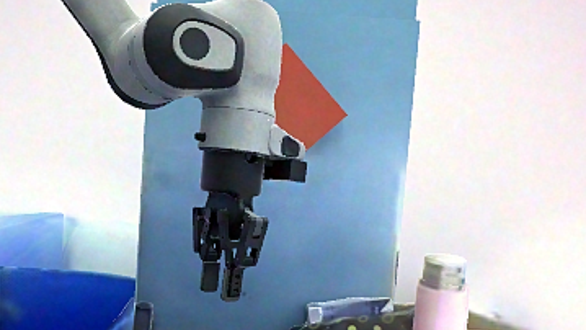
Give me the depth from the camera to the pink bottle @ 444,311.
It's roughly 729 mm from the lens.
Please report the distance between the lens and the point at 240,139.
Maybe 551 mm.
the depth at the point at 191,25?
That's 504 mm.
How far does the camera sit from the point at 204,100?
The camera is 571 mm from the point at 204,100.
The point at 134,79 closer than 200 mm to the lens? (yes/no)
no
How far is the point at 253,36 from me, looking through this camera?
About 561 mm.
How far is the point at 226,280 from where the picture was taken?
It's 553 mm away.
